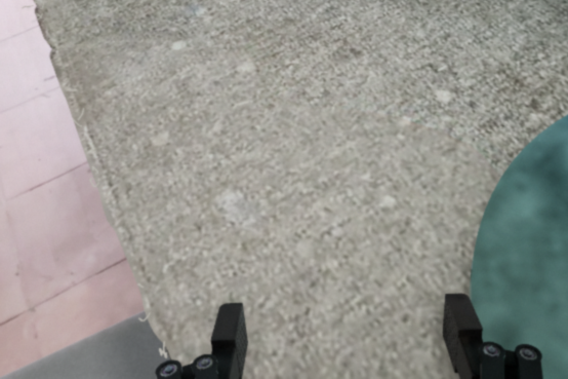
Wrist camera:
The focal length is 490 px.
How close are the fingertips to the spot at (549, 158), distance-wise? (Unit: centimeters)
10.4

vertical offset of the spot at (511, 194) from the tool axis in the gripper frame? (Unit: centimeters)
up: 3.3

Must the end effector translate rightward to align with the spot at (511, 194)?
Yes

